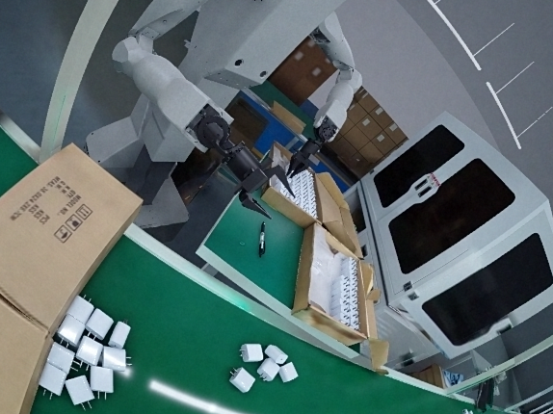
What's the distance to pixel (228, 164) from the camera position?
A: 271 mm B: 66 mm C: 552 mm D: 133 mm
C
Between the white charger plug near (92, 353) and the open cardboard box near (344, 223), which is nearer the lens?
A: the white charger plug B: the open cardboard box
A
Distance from the brown cardboard box near (87, 208) to the white charger plug near (92, 353)?
A: 1020 mm B: 543 mm C: 289 mm
C
Is the brown cardboard box near (87, 208) more distant from the camera than 300 mm?
A: Yes B: No
A
Tell me the distance from the camera to pixel (44, 354).
A: 293 mm B: 202 mm C: 615 mm D: 425 mm
A
At what distance from the camera does pixel (329, 259) appear?
A: 2805 mm B: 1679 mm C: 1006 mm
C
In this picture, how far from the camera is pixel (148, 172)?
A: 2734 mm B: 1053 mm C: 654 mm D: 1697 mm
B
Is it the case that pixel (171, 211) lies farther from the camera than pixel (257, 277)?
A: Yes B: No
A
